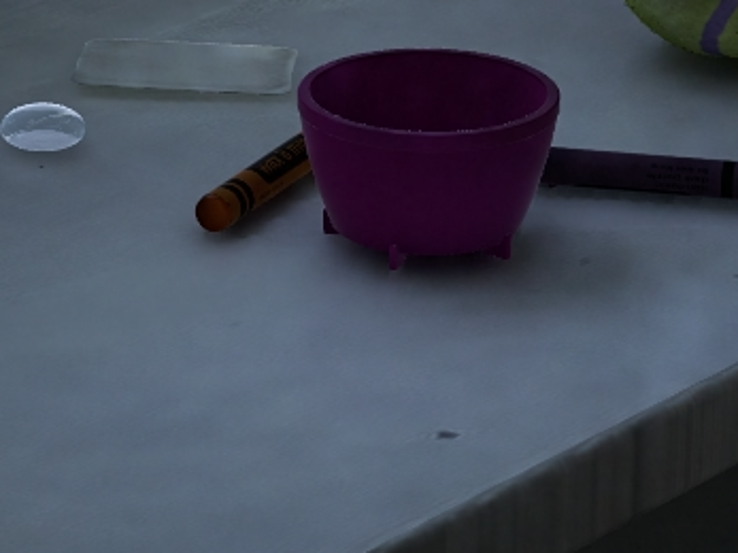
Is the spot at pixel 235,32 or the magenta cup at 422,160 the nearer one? The magenta cup at 422,160.
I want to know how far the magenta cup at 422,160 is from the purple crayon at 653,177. 83mm.
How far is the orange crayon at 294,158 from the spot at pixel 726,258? 108mm.
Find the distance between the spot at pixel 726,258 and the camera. 1049mm.
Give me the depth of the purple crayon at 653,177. 1081mm.
